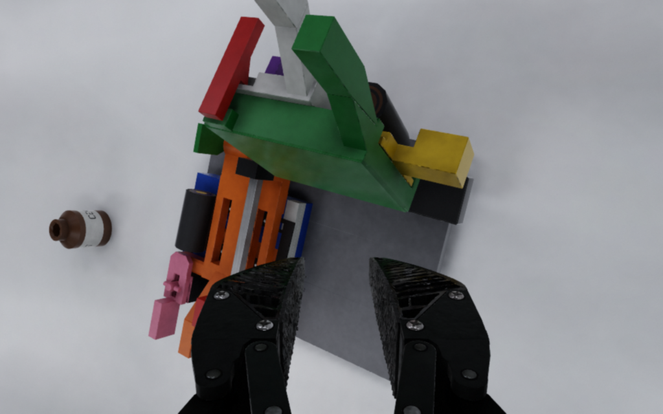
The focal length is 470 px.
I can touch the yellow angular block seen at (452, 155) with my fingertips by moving 0.05 metres right, 0.04 metres up and 0.03 metres forward.
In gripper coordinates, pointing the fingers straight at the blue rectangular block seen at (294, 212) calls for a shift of 0.03 metres left and 0.02 metres down.
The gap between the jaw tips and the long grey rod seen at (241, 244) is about 0.15 metres.
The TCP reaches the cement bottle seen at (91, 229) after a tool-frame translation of 0.25 metres left, 0.08 metres down and 0.27 metres forward.
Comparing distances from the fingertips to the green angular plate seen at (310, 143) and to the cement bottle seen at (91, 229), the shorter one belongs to the green angular plate.
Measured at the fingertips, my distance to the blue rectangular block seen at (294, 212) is 0.16 metres.
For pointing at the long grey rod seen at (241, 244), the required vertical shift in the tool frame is down.
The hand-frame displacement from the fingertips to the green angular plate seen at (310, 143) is 0.01 metres left, 0.05 metres up and 0.03 metres forward.
